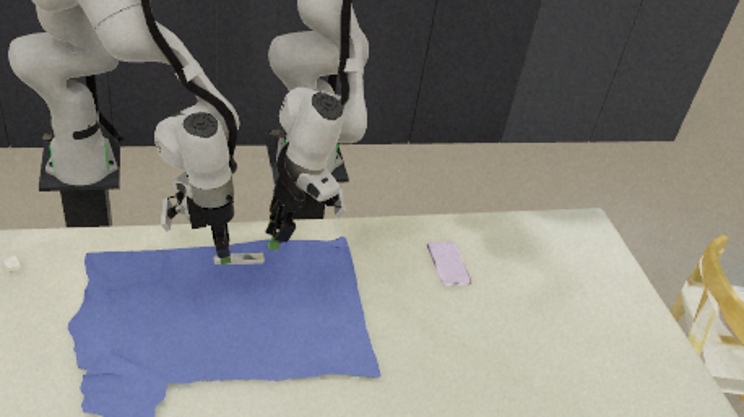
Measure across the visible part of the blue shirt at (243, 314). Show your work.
Actual size ≈ 65.6 cm
Opposite edges: (74, 343), (360, 295)
Size in the image = sqrt((360 - 74)^2 + (343 - 295)^2) = 290 px
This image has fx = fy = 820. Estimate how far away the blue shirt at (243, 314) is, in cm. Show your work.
Distance = focal length * actual size / size in the image = 820 * 65.6 / 290 = 185.5 cm
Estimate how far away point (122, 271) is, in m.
1.938
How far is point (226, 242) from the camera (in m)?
1.722
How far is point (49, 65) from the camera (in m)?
1.917
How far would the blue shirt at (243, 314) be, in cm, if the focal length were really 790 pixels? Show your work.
Distance = focal length * actual size / size in the image = 790 * 65.6 / 290 = 178.7 cm
